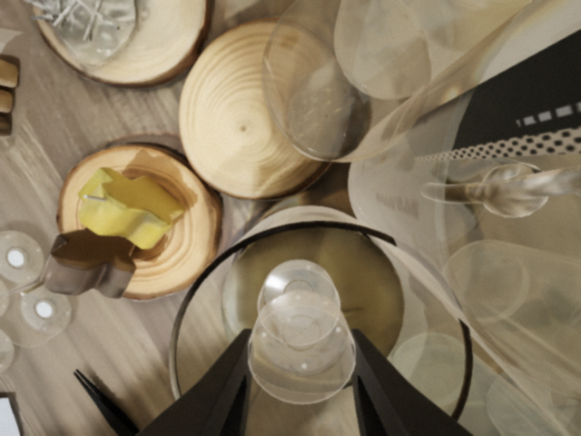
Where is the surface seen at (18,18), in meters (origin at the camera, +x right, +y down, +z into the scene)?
(-0.158, -0.116, 0.161)

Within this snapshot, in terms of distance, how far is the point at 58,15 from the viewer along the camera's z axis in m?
0.146

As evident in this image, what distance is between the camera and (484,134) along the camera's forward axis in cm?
8.2

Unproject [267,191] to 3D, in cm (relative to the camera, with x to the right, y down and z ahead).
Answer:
(-1.4, -1.6, 16.2)

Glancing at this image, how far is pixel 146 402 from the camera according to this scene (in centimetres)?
19.5

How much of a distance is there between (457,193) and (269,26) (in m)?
0.128

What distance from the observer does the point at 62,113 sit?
0.168 meters

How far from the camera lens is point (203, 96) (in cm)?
15.5

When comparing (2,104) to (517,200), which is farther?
(2,104)

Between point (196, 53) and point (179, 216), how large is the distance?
93 mm

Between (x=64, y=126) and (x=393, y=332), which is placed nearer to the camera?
(x=393, y=332)

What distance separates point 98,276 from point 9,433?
0.177 m

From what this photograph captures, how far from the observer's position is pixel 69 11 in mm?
144

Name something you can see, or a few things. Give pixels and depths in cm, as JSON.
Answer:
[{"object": "brown candle", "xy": [84, 268], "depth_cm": 12.4}, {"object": "wooden coaster", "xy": [172, 33], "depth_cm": 15.0}, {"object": "clear cylindrical container", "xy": [297, 80], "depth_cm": 14.9}, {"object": "clear plastic cup", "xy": [290, 364], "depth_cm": 11.0}, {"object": "yellow candle", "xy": [110, 212], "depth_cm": 11.9}, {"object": "black tweezers", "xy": [102, 402], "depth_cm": 18.7}]

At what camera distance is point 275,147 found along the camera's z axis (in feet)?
0.520

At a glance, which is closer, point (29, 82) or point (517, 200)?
point (517, 200)

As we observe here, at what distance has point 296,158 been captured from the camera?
0.159 metres

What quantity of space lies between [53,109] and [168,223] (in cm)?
11.3
